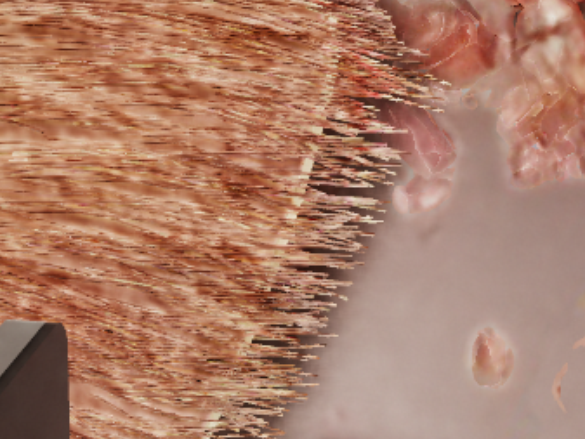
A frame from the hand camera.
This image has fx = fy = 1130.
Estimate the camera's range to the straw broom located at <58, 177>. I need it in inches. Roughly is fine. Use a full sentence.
Measured from the camera, the straw broom located at <58, 177> is 14 in away.
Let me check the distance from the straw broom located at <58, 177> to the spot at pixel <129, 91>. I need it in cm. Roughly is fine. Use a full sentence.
The 3D distance between the straw broom located at <58, 177> and the spot at pixel <129, 91> comes to 4 cm.
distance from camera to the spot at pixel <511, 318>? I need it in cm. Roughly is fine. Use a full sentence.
The z-distance from the camera to the spot at pixel <511, 318> is 38 cm.
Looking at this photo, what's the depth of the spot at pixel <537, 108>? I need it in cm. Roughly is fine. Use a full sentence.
In camera coordinates, the spot at pixel <537, 108> has a depth of 36 cm.
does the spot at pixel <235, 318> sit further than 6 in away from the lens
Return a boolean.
True
